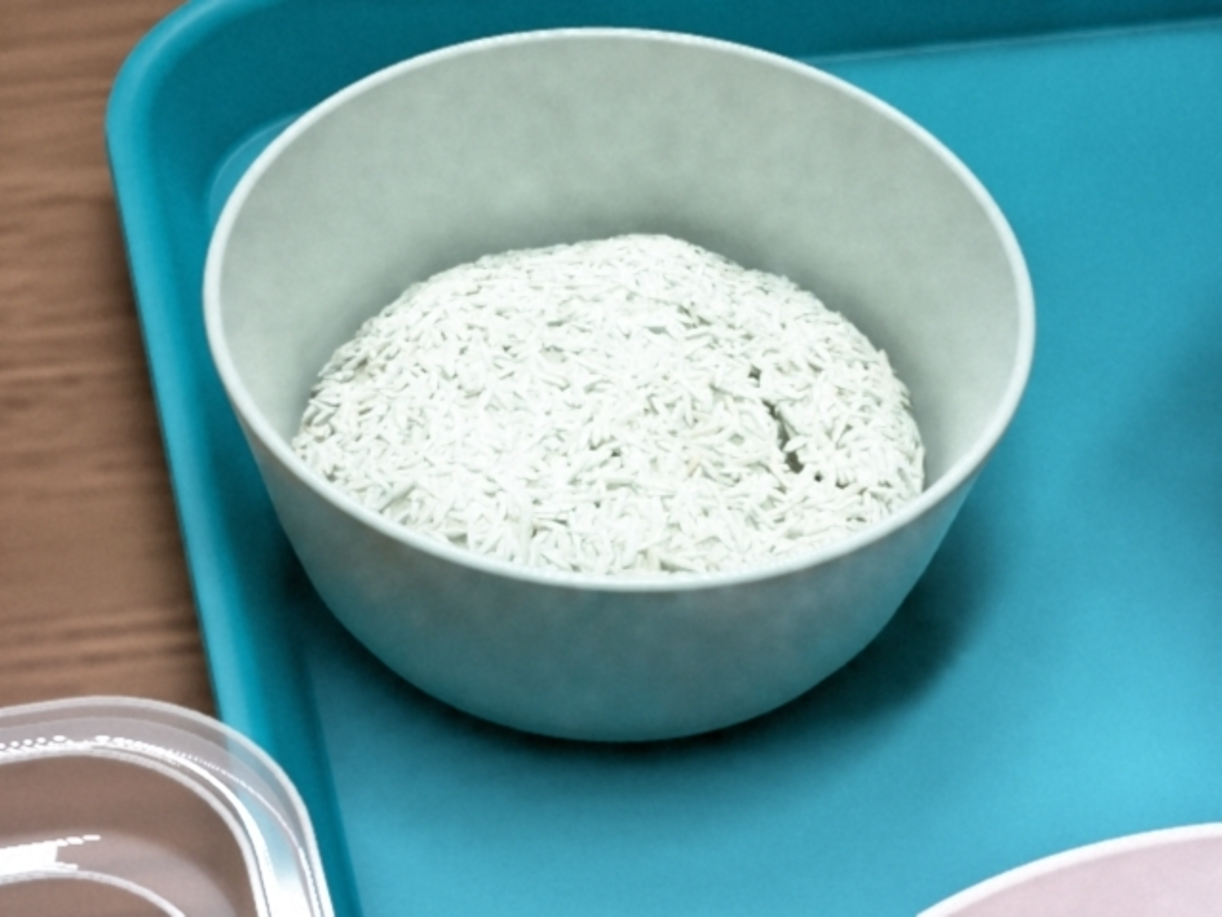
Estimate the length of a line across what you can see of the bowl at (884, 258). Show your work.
Physical size: about 11.8 cm
Edge pixels: (253, 164), (931, 557)
Size in pixels = sqrt((931 - 253)^2 + (557 - 164)^2) = 784 px
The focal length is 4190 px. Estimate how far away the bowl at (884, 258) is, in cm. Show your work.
Distance = focal length * physical size / size in pixels = 4190 * 11.8 / 784 = 63.1 cm
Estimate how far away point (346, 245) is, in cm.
63.0
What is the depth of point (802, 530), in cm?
60.2
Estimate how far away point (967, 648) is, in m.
0.616
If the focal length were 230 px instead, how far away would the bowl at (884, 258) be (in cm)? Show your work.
Distance = focal length * physical size / size in pixels = 230 * 11.8 / 784 = 3.5 cm
